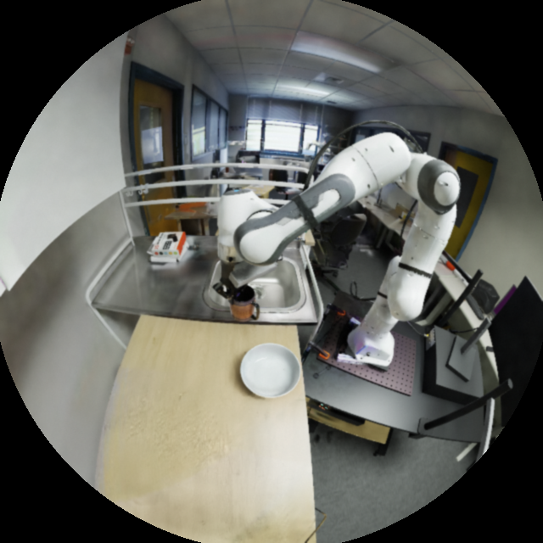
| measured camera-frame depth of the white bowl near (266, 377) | 21.3 inches |
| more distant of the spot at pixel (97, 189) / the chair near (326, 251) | the chair near (326, 251) |
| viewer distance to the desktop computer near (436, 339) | 25.1 inches |
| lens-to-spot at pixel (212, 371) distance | 21.5 inches |
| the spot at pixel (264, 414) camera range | 17.8 inches |
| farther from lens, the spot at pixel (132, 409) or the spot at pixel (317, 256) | the spot at pixel (317, 256) |
